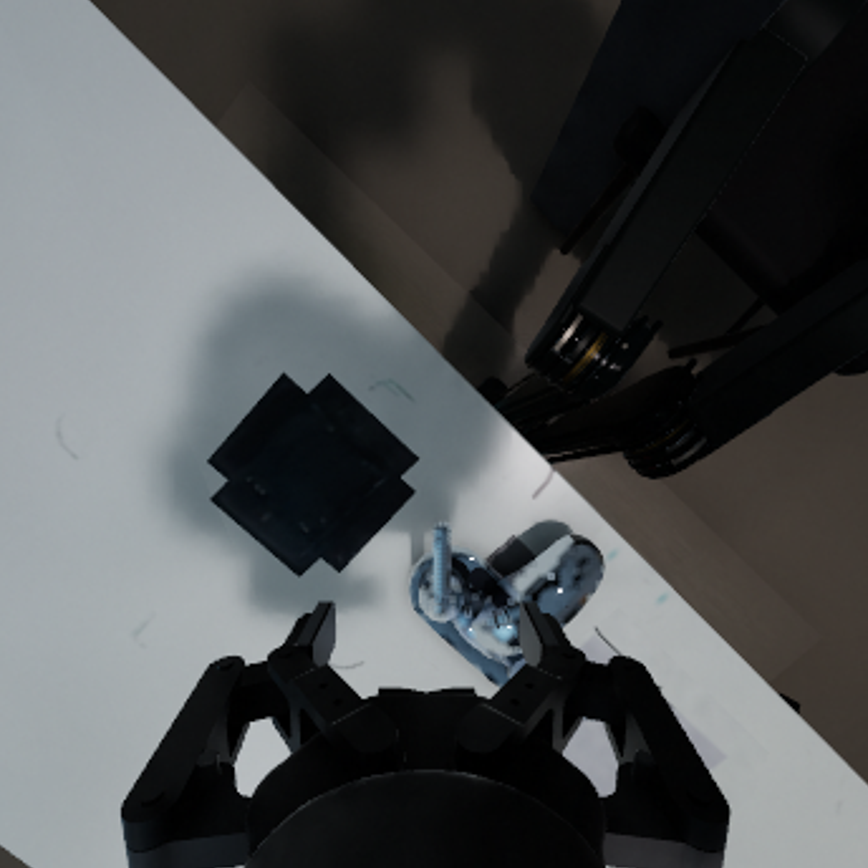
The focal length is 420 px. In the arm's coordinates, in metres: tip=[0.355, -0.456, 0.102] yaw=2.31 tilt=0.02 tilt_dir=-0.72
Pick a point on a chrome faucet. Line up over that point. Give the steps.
Chrome faucet: pixel (480, 609)
Spot straight below the gripper: (431, 527)
Offset right in the image ≈ 0.038 m
Offset up in the image ≈ -0.053 m
Image right, in the arm's axes = (cos(yaw), sin(yaw)) = (cos(2.31), sin(2.31)) = (-0.674, 0.739)
Image up, in the arm's axes = (-sin(yaw), cos(yaw)) = (-0.739, -0.674)
Move = offset right × image right + offset up × image up = 0.038 × (-0.674, 0.739) + (-0.053) × (-0.739, -0.674) = (0.014, 0.064) m
Target = tip + move = (0.355, -0.456) + (0.014, 0.064) = (0.369, -0.392) m
Length of the move = √(0.014² + 0.064²) = 0.066 m
Lined up to begin with (within 0.02 m)? 0.066 ≥ 0.02, so no
